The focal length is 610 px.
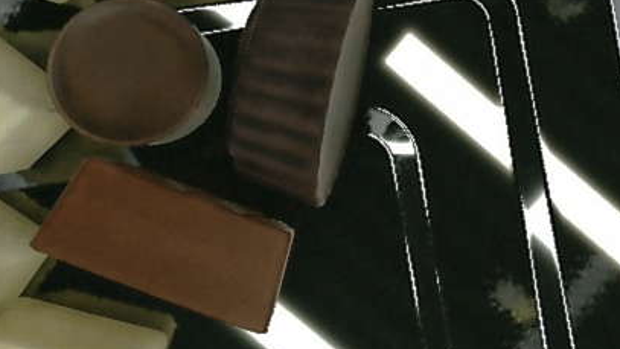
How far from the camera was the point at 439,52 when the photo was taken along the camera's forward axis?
10.8 centimetres

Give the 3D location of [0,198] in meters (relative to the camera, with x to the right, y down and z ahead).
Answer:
(-0.053, 0.004, 0.111)

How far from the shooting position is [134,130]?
0.09 meters

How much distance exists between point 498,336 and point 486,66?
0.05 metres

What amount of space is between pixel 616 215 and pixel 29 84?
0.341 ft

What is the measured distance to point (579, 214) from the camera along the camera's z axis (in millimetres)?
107

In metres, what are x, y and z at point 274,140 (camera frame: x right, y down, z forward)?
(-0.005, -0.005, 0.088)

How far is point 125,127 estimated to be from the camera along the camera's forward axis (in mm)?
93

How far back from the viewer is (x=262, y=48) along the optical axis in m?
0.09

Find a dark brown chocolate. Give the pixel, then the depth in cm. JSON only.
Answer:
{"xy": [115, 78], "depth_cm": 9.3}

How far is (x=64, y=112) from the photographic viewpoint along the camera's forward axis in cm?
9.3

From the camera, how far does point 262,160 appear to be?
9.1 centimetres

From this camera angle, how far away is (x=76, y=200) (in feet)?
0.30

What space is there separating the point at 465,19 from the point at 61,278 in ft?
0.28

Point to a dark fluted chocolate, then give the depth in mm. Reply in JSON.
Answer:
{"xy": [287, 140], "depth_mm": 87}
